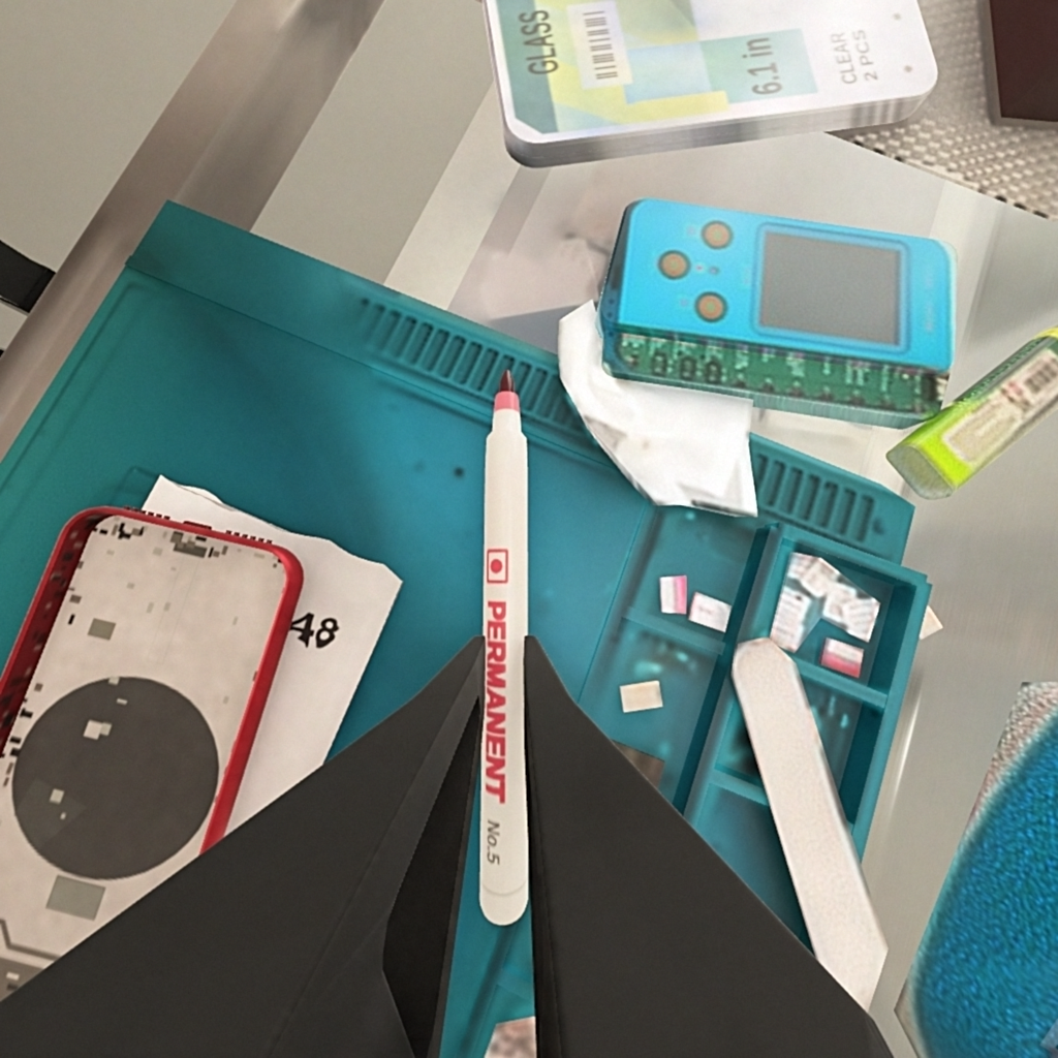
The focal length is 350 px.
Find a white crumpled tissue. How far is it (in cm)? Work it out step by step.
Pixel: (666, 447)
Edges: (558, 362), (752, 483)
Size in the image = √((752 - 558)² + (483 - 362)²) = 229 px
Actual size ≈ 7.6 cm
Distance = focal length · actual size / size in the image = 350 · 7.6 / 229 = 11.6 cm
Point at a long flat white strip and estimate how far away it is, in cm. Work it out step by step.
Pixel: (757, 680)
Edges: (779, 834), (843, 814)
Size in the image = √((843 - 779)² + (834 - 814)²) = 67 px
Actual size ≈ 2.0 cm
Distance = focal length · actual size / size in the image = 350 · 2.0 / 67 = 10.4 cm
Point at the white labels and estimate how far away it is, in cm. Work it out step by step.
Pixel: (797, 609)
Edges: (779, 598), (874, 622)
Size in the image = √((874 - 779)² + (622 - 598)²) = 98 px
Actual size ≈ 3.1 cm
Distance = focal length · actual size / size in the image = 350 · 3.1 / 98 = 11.1 cm
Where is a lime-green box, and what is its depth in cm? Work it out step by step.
Pixel: (1033, 369)
Edges: (969, 387), (1013, 444)
Size in the image = √((1013 - 969)² + (444 - 387)²) = 72 px
Actual size ≈ 2.4 cm
Distance = focal length · actual size / size in the image = 350 · 2.4 / 72 = 11.7 cm
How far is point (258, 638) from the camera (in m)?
0.106
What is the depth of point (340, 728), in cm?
10.9
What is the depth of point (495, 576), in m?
0.092
